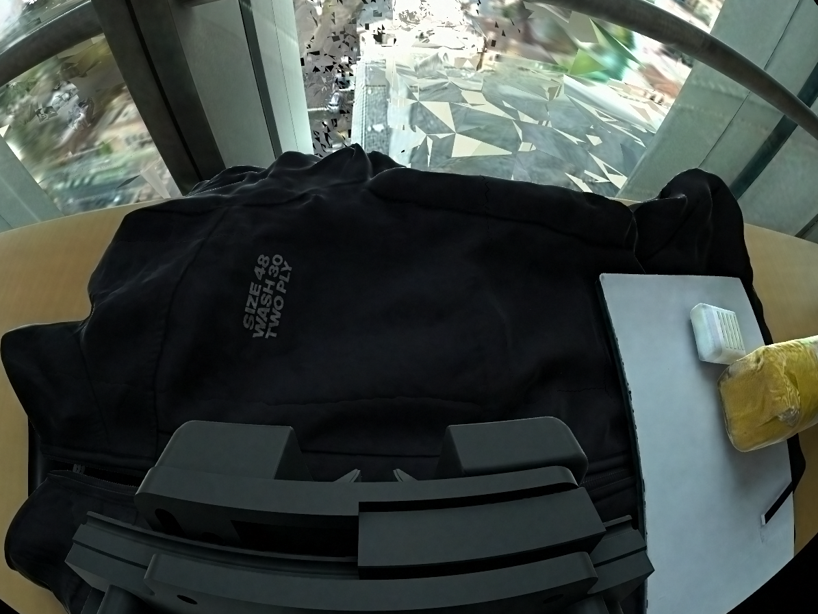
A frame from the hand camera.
I can touch point (260, 146) with my fingertips by moving 147 mm left, 149 mm up and 364 mm forward.
I can touch point (338, 284) with my fingertips by moving 22 mm left, 56 mm up and 96 mm forward.
I can touch point (517, 358) with my fingertips by moving 78 mm right, 27 mm up and 55 mm forward.
